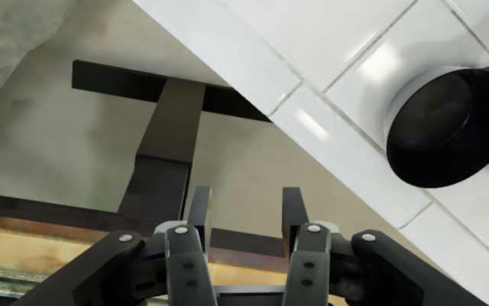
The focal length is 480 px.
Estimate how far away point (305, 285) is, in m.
0.13
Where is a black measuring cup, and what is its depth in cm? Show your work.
Pixel: (456, 101)
Edges: (436, 67), (436, 187)
Size in the image = 187 - 67 = 120 px
Physical size ≈ 8.7 cm
Depth = focal length * physical size / size in the image = 480 * 8.7 / 120 = 34.8 cm
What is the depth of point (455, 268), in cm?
43.3
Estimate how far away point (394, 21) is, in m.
0.34
